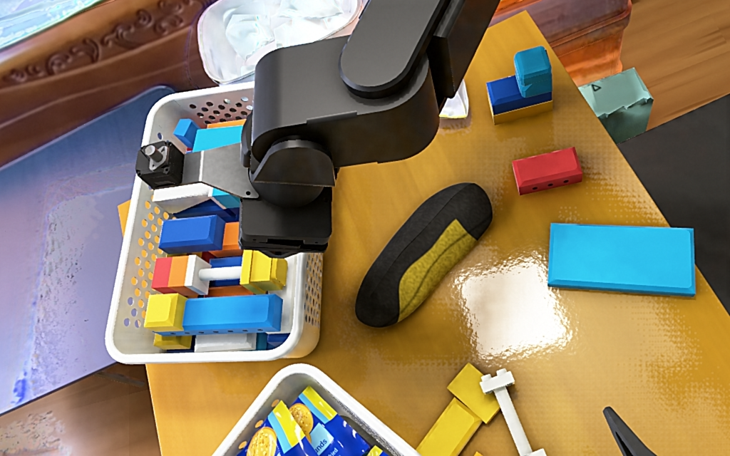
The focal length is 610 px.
[request] Estimate depth: the flat yellow brick at pixel (472, 399). (in centimeters)
[reply] 58.0 centimetres.
[request] Looking at this photo, what's the depth of the dark blue brick at pixel (175, 242)? (in centimeters)
[reply] 64.3 centimetres.
[request] What's the depth of the yellow toy block at pixel (166, 343) in this frame? (in centimeters)
[reply] 62.9 centimetres.
[request] Compute the depth of pixel (147, 152) in camera coordinates. (in centimeters)
[reply] 41.5 centimetres.
[request] What depth does the camera see the small yellow brick at pixel (170, 308) at? (in centimeters)
[reply] 59.0 centimetres.
